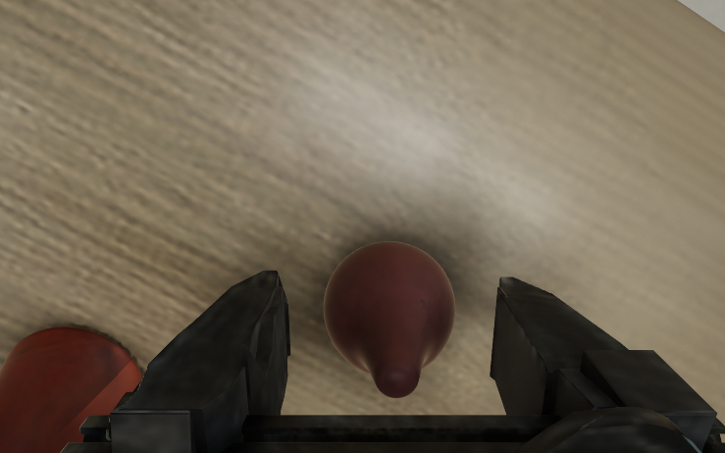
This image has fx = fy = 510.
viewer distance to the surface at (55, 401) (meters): 0.12
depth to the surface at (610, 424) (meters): 0.06
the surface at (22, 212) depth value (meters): 0.13
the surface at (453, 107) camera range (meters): 0.12
